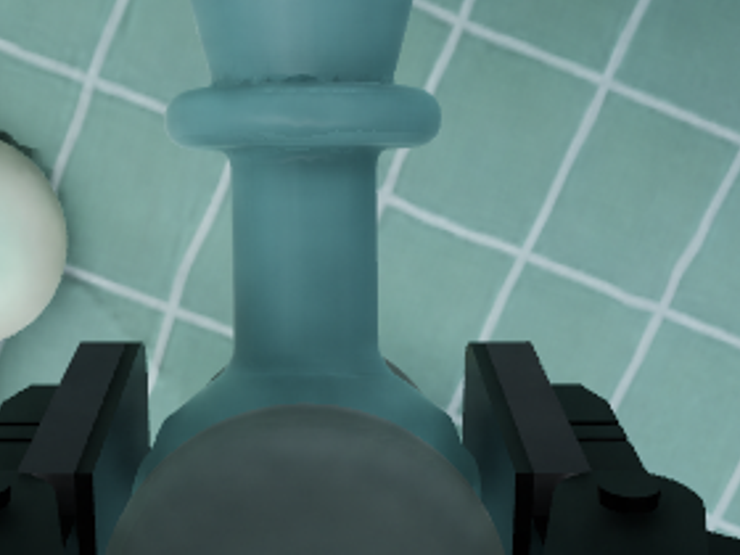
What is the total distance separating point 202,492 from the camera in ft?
0.37

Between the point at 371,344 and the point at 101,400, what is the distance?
0.03 metres

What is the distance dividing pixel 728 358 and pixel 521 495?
26.3 centimetres

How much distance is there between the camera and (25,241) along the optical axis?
34.0 cm

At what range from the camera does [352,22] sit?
139 mm

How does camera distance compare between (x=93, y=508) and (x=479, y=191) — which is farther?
(x=479, y=191)

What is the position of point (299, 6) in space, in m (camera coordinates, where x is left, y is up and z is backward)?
(0.007, 0.026, -0.137)

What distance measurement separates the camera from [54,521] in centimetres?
11.1

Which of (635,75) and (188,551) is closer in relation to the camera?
(188,551)

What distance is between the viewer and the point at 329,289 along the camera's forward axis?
0.466ft

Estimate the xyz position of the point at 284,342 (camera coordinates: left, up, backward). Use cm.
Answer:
(0.9, -0.6, -14.2)

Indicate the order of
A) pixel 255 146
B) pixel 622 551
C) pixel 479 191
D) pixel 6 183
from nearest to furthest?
pixel 622 551 → pixel 255 146 → pixel 6 183 → pixel 479 191

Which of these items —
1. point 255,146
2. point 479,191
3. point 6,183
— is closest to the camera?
point 255,146

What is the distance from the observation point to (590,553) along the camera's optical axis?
108 mm

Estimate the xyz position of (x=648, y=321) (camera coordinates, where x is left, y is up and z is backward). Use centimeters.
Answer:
(-7.2, -1.1, -37.2)

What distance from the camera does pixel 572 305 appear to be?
371 mm

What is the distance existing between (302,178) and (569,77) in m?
0.22

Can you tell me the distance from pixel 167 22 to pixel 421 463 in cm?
24.7

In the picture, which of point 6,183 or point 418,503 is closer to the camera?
point 418,503

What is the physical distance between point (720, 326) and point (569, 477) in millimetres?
262

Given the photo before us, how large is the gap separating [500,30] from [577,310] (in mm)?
75

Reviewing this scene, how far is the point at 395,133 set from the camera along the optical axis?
0.14m

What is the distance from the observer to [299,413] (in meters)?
0.12
